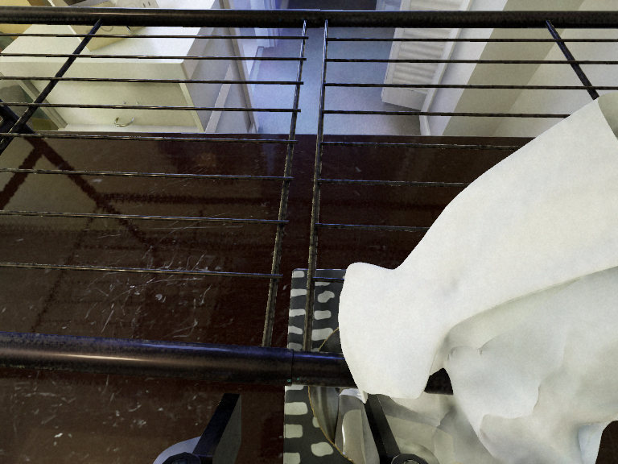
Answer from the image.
What depth does the camera see point (x=83, y=337) at in cm? A rough figure will do. Answer in JSON. Answer: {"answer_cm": 12}
which one closer to camera, point (x=371, y=339) or point (x=368, y=174)? Answer in JSON. Answer: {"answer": "point (x=371, y=339)"}
Checking: how far is point (x=411, y=199) from my camera right now in cm? A rough figure will do. Answer in JSON. Answer: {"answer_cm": 33}
